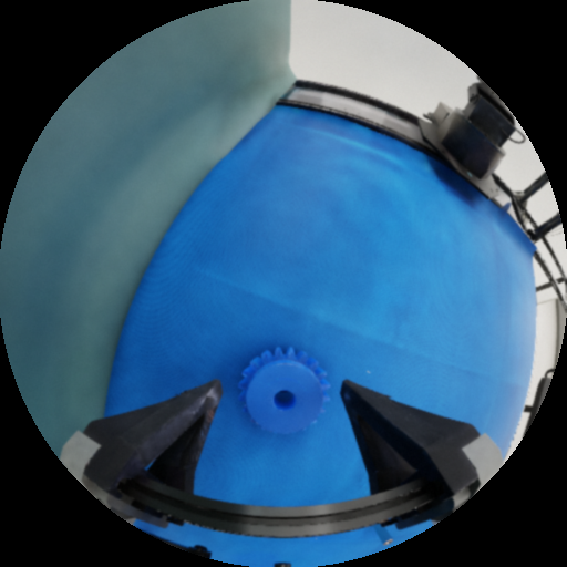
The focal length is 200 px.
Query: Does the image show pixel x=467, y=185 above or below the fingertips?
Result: Above
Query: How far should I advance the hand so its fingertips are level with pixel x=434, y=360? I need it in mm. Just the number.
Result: 40
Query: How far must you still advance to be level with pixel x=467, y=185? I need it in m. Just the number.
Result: 0.170
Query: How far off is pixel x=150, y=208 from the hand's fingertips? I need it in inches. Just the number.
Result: 8.2
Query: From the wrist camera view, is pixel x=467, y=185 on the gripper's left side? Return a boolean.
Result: False
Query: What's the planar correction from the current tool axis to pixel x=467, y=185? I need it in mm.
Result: right: 345, then up: 207
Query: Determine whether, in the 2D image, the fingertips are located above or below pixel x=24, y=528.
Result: Above
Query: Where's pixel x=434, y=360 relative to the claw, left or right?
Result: right
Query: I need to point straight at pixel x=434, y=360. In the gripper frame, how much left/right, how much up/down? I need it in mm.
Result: right: 161, then down: 31
